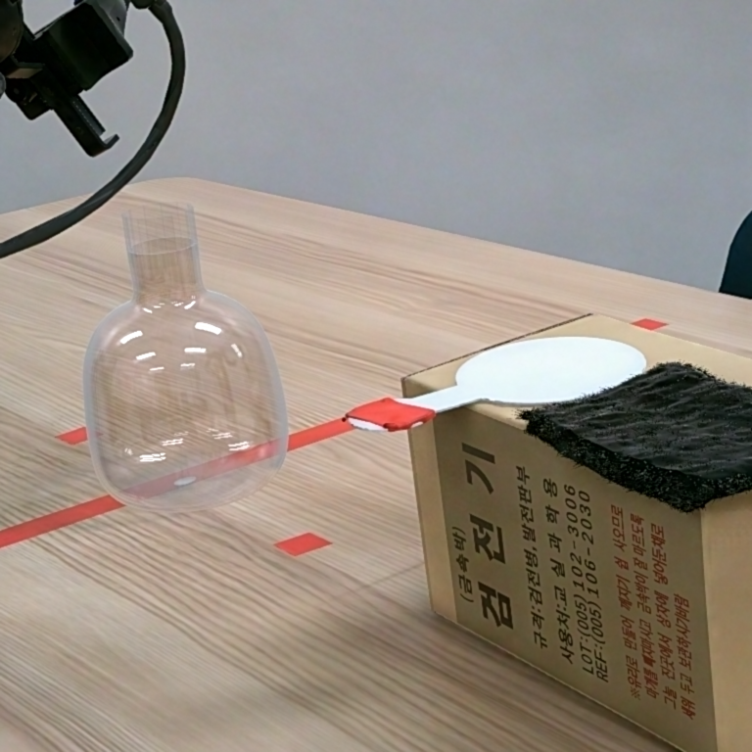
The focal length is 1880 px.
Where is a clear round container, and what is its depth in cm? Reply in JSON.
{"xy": [162, 446], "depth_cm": 86.1}
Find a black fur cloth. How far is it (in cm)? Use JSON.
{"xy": [648, 441], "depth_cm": 61.3}
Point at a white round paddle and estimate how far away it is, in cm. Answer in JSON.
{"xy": [585, 373], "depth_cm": 69.9}
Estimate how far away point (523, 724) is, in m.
0.665
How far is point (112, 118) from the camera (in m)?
1.639
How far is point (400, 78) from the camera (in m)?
1.634
